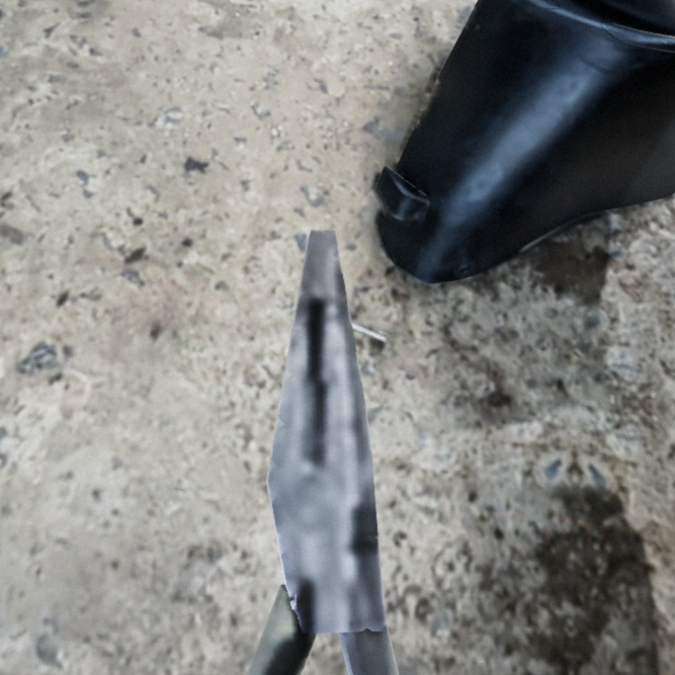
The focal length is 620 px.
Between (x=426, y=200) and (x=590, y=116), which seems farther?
(x=426, y=200)

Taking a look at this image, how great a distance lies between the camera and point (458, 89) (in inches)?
13.71

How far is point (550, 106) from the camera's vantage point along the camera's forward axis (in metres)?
0.315

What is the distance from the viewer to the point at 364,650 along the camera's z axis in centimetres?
11.2

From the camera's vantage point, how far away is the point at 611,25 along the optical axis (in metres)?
0.306

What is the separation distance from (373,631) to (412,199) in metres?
0.279

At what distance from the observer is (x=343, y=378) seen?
12.3 centimetres

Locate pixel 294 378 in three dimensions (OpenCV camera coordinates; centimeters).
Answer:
(-0.8, 0.8, 12.1)

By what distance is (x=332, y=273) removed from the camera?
0.425ft

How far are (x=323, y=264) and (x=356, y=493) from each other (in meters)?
0.047

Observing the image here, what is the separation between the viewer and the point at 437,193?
362 mm

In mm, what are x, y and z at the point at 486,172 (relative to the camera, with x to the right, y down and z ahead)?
(78, -87, 349)

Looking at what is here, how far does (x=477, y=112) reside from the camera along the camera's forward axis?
33.7cm

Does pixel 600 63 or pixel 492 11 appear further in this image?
pixel 492 11

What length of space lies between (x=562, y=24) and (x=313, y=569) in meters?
0.290

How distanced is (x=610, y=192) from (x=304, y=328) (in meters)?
0.352

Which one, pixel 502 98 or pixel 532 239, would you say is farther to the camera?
pixel 532 239
